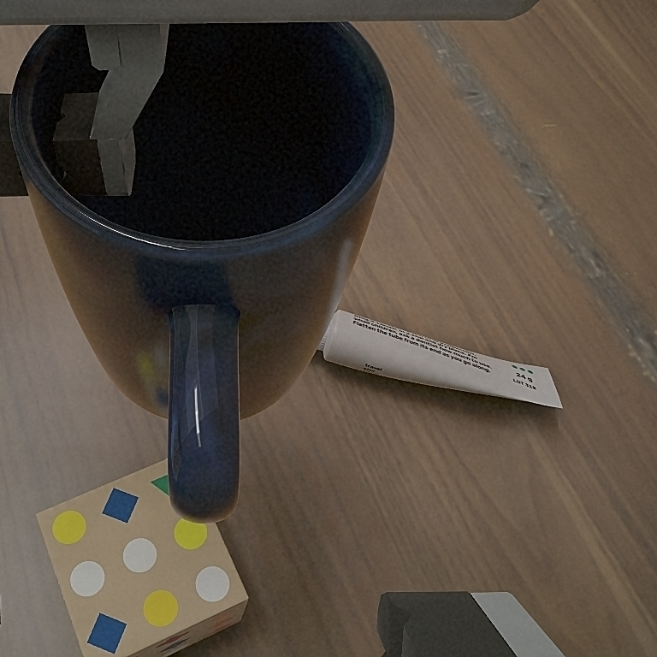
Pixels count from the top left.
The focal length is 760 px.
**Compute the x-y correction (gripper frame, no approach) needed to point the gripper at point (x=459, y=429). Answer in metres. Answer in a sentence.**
In the tool frame, pointing the fingers straight at point (x=459, y=429) calls for a shift of 0.116 metres right and 0.040 metres down.

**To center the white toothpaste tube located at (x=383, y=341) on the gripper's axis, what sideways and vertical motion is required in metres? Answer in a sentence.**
To center the white toothpaste tube located at (x=383, y=341) on the tool axis, the gripper moves 0.080 metres right and 0.000 metres up.

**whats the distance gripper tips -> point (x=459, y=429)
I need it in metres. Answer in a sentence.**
The distance separating point (x=459, y=429) from the fingertips is 0.275 metres.

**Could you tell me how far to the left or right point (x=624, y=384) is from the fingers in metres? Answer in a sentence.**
To line the gripper up with point (x=624, y=384), it needs to move 0.199 metres right.

